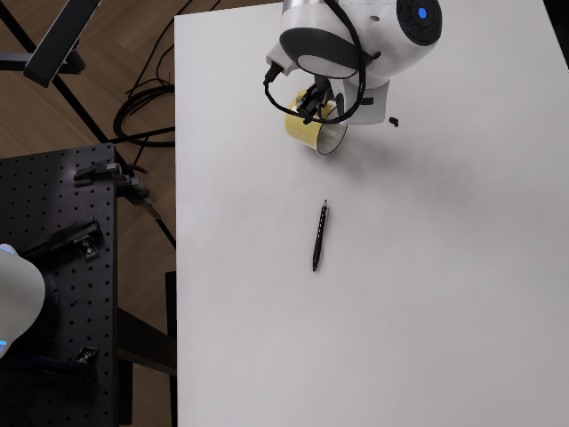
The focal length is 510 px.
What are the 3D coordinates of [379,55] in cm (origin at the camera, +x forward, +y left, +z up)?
(56.1, -10.4, 17.4)

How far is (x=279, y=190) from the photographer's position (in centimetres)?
96.8

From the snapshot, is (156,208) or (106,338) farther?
(156,208)

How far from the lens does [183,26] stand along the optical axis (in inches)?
44.85

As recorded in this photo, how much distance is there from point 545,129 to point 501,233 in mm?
237

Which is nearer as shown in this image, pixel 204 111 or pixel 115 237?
pixel 115 237

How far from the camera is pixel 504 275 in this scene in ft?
2.869

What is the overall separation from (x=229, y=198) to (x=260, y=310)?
0.733 ft

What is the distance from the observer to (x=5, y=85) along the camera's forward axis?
2.025 m

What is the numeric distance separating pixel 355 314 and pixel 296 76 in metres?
0.507

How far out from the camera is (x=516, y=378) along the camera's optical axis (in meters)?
0.811

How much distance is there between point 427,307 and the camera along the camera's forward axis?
0.864 meters

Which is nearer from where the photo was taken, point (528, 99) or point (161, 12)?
point (528, 99)

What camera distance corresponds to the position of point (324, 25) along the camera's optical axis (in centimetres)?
55.5

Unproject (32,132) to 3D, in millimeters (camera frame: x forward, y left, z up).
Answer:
(1932, 954, 304)

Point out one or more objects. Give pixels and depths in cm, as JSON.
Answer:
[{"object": "black pen", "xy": [316, 257], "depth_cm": 90.0}]

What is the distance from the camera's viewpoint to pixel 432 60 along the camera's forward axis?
105.3cm

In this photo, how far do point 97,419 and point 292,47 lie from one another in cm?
62.4
